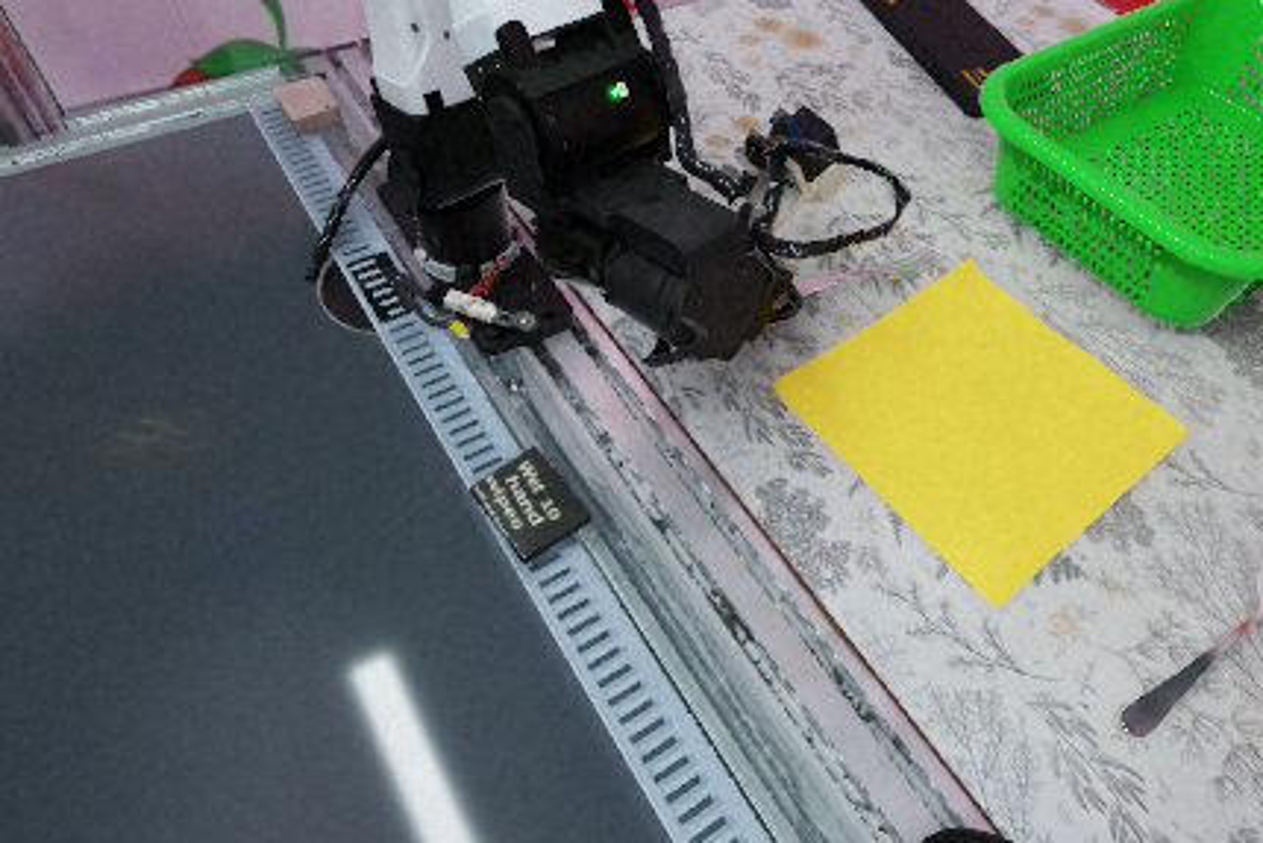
- Give me the width of the yellow napkin, please.
Options: 41 millimeters | 70 millimeters | 198 millimeters | 118 millimeters
- 198 millimeters
